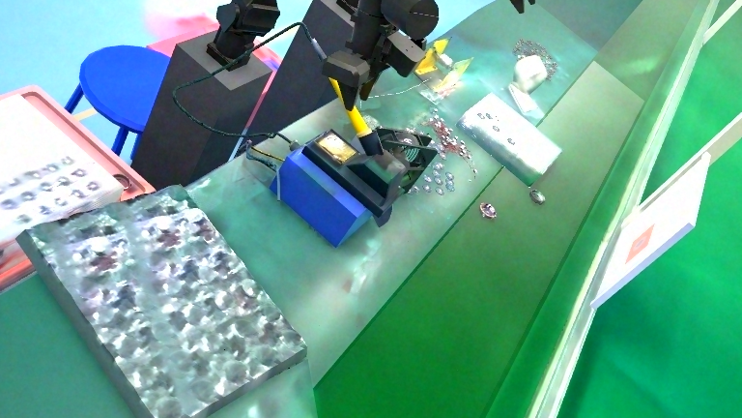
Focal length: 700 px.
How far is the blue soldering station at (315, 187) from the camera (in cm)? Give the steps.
Physical size ≈ 18.9 cm
Edge pixels: (290, 144), (345, 239)
Size in pixels = √((345 − 290)² + (239 − 144)²) = 110 px
Distance = focal length × physical size ÷ size in pixels = 700 × 18.9 ÷ 110 = 120.3 cm
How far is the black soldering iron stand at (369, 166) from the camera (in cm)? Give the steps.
Physical size ≈ 16.4 cm
Edge pixels: (327, 131), (401, 194)
Size in pixels = √((401 − 327)² + (194 − 131)²) = 97 px
Distance = focal length × physical size ÷ size in pixels = 700 × 16.4 ÷ 97 = 118.4 cm
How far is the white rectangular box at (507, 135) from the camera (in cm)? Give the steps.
Physical size ≈ 22.6 cm
Edge pixels: (472, 106), (547, 169)
Size in pixels = √((547 − 472)² + (169 − 106)²) = 98 px
Distance = focal length × physical size ÷ size in pixels = 700 × 22.6 ÷ 98 = 161.4 cm
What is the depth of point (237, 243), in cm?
106.1
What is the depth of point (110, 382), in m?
0.82
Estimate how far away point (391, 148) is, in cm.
122.9
